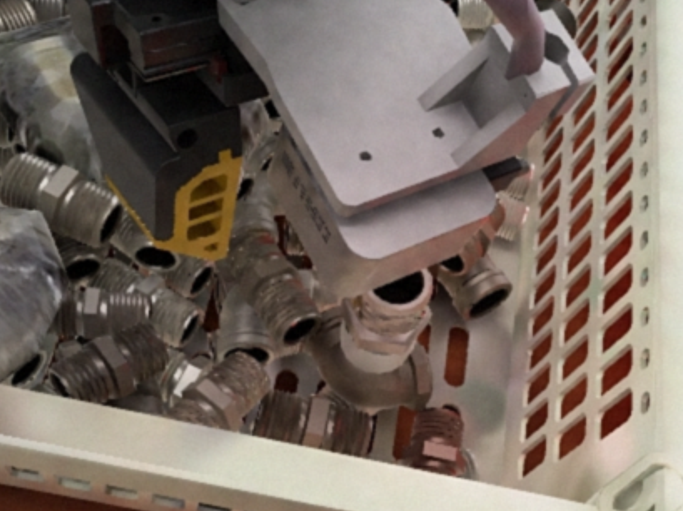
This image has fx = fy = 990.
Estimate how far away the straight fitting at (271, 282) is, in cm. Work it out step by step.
Actual span: about 2.1 cm
Endpoints: (246, 302), (293, 265)
Span in pixels = sqrt((293 - 246)^2 + (302 - 265)^2) = 60 px
Distance = focal length * actual span / span in pixels = 990 * 2.1 / 60 = 34.6 cm
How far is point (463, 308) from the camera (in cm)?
41.5
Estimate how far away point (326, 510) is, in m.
0.25
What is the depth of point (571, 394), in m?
0.43
